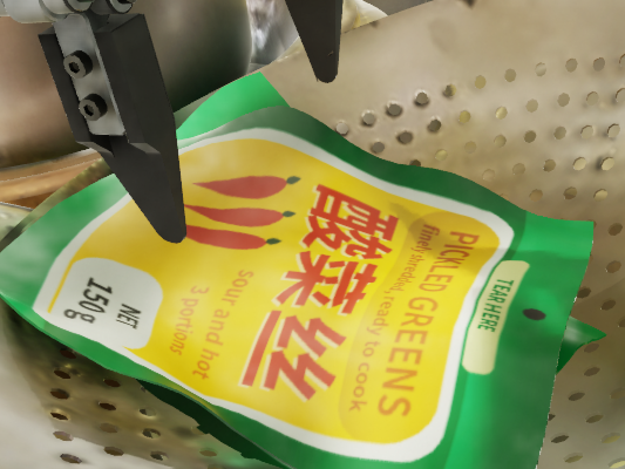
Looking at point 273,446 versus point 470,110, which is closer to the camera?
point 273,446

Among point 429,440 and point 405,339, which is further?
point 405,339

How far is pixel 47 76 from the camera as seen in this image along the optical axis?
482mm

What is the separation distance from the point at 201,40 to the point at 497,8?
0.21m

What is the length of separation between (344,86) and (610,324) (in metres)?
0.16

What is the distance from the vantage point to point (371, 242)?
0.30 meters

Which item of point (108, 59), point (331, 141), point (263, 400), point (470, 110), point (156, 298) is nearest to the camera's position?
point (108, 59)

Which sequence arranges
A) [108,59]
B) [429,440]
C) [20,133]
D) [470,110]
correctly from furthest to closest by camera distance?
[20,133], [470,110], [429,440], [108,59]

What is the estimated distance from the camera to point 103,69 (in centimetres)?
19.3

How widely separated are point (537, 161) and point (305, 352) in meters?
0.14

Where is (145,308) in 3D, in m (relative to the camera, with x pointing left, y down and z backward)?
(0.053, 0.024, -0.286)

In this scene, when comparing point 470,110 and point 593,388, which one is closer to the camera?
point 593,388

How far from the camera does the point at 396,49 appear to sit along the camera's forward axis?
386 mm

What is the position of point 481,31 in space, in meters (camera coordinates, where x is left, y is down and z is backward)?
(-0.071, -0.086, -0.375)

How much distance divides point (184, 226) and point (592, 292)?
5.97 inches

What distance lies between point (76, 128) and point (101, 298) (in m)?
0.09

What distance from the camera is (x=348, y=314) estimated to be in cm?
27.1

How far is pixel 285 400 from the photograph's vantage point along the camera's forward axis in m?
0.25

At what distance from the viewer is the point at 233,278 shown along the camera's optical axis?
11.47 inches

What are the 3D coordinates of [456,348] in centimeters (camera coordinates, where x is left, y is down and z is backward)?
(-4.0, 3.2, -24.6)

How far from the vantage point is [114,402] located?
27.1cm

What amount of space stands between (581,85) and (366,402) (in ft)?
0.57

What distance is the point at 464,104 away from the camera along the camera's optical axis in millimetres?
373
